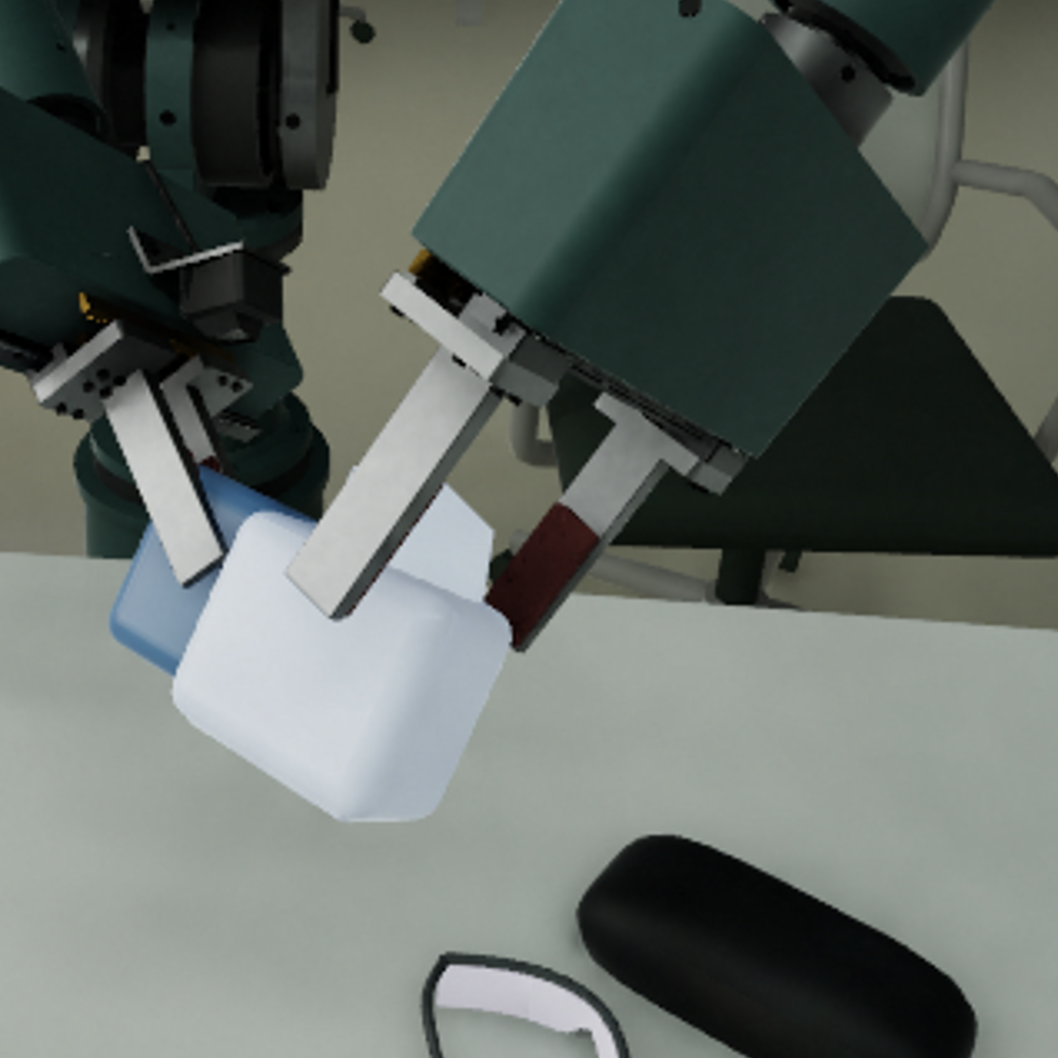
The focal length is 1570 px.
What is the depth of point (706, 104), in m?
0.308
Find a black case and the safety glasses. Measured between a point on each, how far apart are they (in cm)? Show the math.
Black case: pixel (796, 966), depth: about 50.4 cm
Safety glasses: pixel (470, 973), depth: about 51.9 cm
Offset in the image plane: about 10.4 cm
Depth offset = 51.9 - 50.4 = 1.5 cm
Distance = sqrt(offset in the image plane^2 + depth offset^2) = sqrt(10.4^2 + 1.5^2) = 10.5 cm
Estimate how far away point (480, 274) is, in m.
0.324
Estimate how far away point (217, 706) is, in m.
0.414
